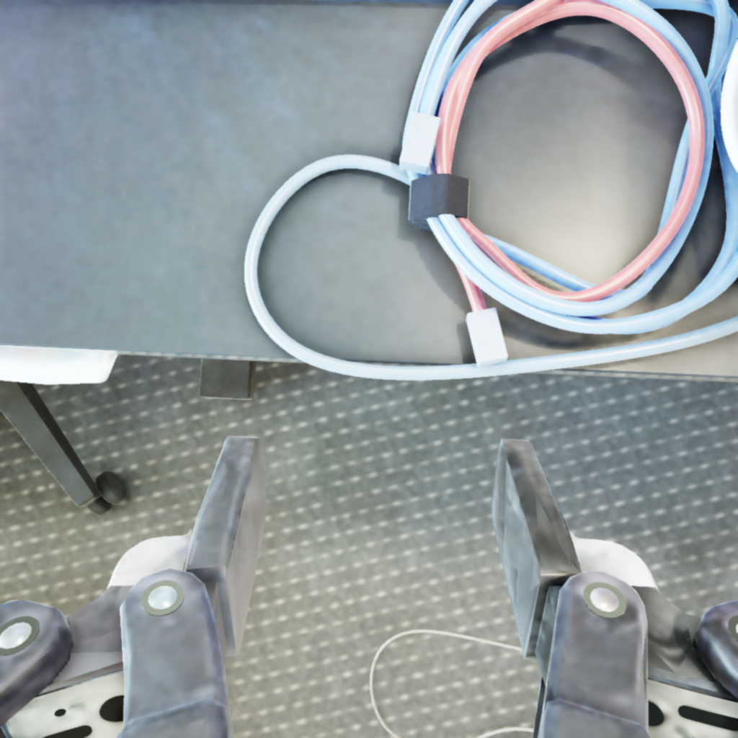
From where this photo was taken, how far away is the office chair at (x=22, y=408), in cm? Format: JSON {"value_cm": 85.6}
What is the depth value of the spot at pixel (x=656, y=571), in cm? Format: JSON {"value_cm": 89.6}
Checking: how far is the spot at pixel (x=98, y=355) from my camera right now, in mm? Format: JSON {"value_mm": 292}
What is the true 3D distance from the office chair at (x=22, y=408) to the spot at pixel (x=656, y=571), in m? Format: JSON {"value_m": 0.880}
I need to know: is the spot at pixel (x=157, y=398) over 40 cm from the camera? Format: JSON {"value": true}
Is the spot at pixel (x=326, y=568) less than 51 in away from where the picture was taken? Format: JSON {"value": true}
